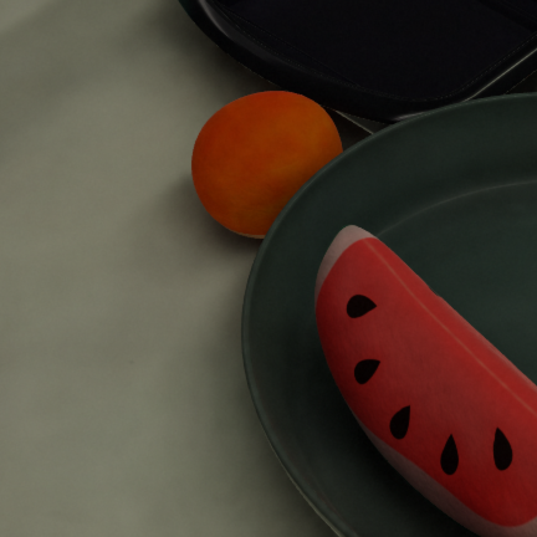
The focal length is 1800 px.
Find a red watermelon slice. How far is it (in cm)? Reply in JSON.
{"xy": [461, 440], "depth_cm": 54.6}
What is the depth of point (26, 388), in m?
0.616
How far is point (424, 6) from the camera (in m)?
0.780
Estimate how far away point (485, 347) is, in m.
0.559
